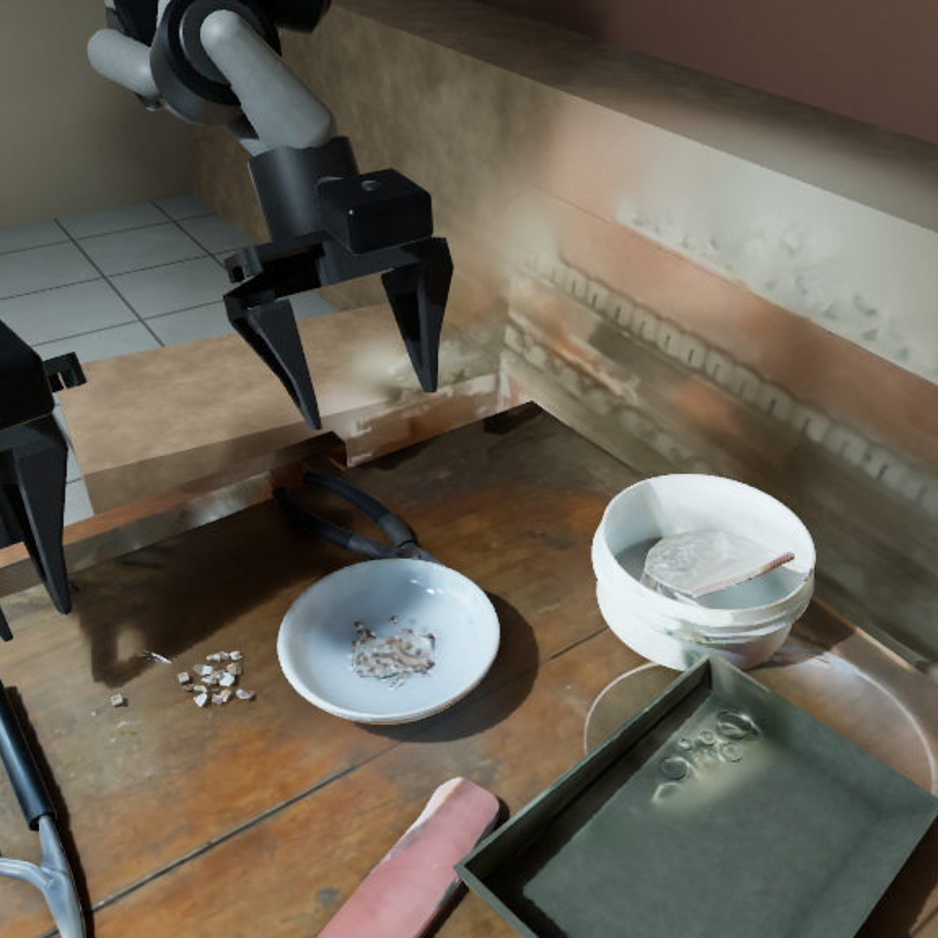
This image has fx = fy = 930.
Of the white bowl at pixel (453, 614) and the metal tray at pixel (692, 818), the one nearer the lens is the metal tray.
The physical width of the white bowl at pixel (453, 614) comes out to 100mm.
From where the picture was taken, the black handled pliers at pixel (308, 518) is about 519mm away.
